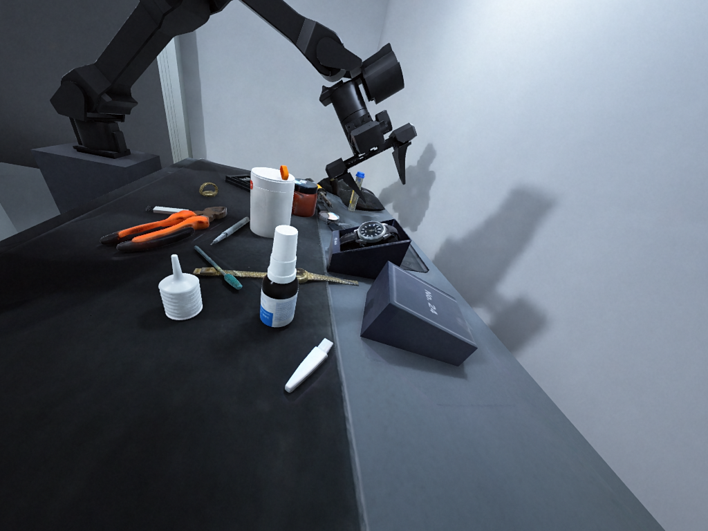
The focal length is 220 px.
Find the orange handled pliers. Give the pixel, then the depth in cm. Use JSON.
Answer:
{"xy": [184, 218], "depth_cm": 32.5}

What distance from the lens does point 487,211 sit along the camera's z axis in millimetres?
355

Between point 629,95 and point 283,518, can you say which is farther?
point 629,95

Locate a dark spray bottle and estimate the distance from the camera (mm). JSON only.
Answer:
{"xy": [278, 287], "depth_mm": 197}

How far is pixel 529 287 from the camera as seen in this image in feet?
0.935

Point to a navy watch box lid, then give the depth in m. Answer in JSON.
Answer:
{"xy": [402, 311], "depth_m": 0.219}

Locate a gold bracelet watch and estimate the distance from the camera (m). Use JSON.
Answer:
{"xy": [302, 274], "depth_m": 0.292}

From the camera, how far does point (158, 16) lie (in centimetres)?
35.0

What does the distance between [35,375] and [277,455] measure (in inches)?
6.65

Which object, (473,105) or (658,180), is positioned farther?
(473,105)

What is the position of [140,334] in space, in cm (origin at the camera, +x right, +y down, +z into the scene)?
(-18.0, 5.8, 18.4)

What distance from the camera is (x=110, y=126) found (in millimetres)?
456

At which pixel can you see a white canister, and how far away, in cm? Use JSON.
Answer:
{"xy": [265, 198], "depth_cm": 32.8}

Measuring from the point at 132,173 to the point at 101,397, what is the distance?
54.0 centimetres

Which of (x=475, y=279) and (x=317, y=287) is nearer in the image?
(x=317, y=287)

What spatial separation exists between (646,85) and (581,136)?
51mm

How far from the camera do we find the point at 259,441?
148 millimetres

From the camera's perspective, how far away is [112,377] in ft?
0.510

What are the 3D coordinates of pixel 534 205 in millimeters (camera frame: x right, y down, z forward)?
(238, -79, 289)

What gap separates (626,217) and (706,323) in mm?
100

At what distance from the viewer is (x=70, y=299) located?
0.635 feet

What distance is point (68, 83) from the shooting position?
390 mm
